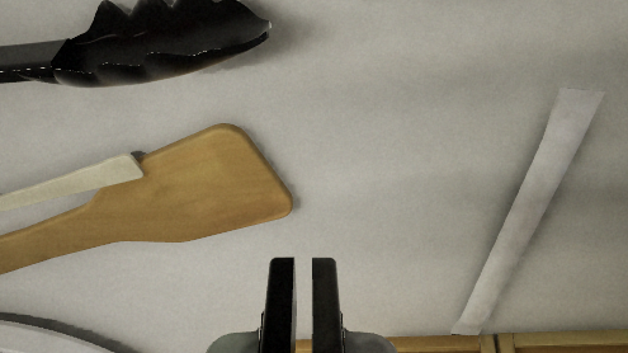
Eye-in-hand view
The depth of the white wrapped straw near 520,219 is 9.9 inches.
From where the picture was taken, the wooden utensil near 176,179 is about 10.1 inches away.
The distance from the camera to the fork near 122,164 is 9.8 inches.
Measured from the camera, the point at 169,314 is 13.7 inches away.
The range from the camera to the point at 387,123 is 9.1 inches.
The distance from the camera to the point at 26,164 is 10.5 inches.
